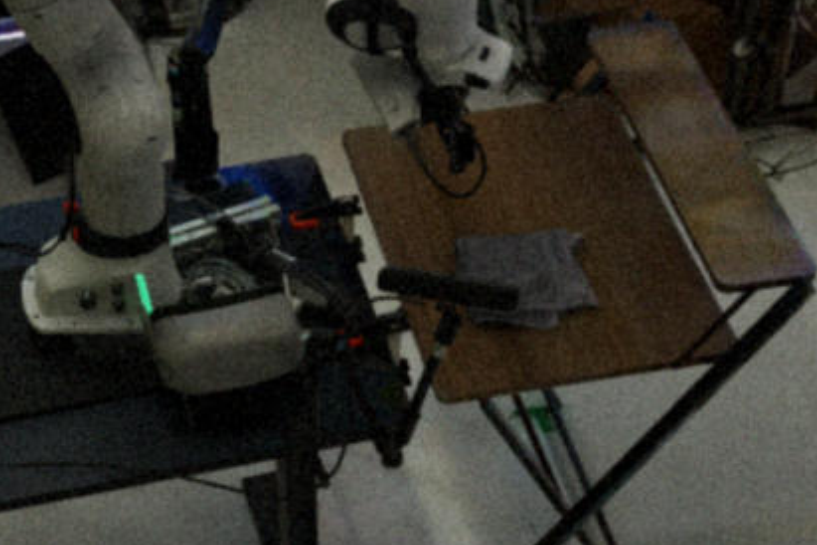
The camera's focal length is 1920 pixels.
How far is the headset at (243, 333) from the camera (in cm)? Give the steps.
Actual span ≈ 19.4 cm
Edges: (153, 352), (297, 322)
Span in pixels = √((297 − 153)² + (352 − 322)²) = 147 px
Depth = focal length × actual span ÷ span in pixels = 1920 × 19.4 ÷ 147 = 253.4 cm
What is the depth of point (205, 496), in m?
3.536
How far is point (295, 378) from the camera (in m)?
2.671
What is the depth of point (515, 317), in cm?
278.6
